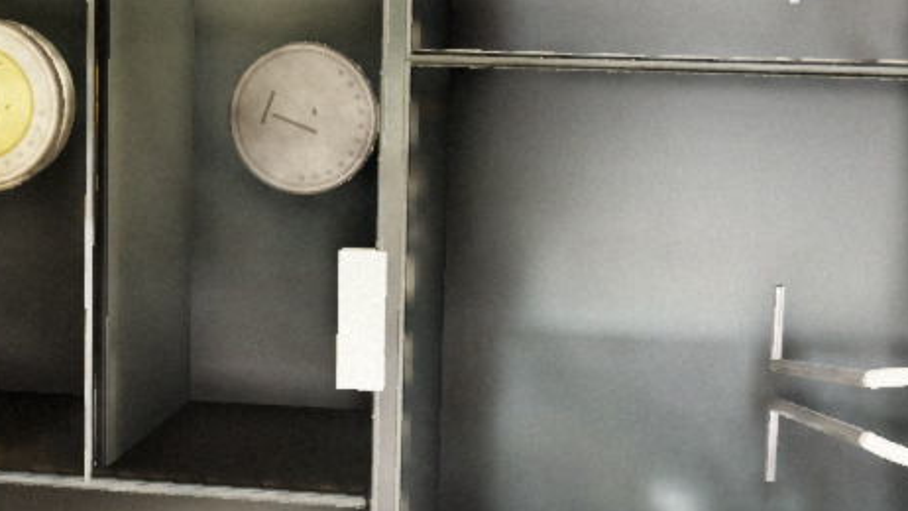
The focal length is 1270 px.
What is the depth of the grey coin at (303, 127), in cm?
19.9
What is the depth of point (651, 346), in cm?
19.8
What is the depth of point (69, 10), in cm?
20.6
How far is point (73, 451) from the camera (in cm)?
18.1
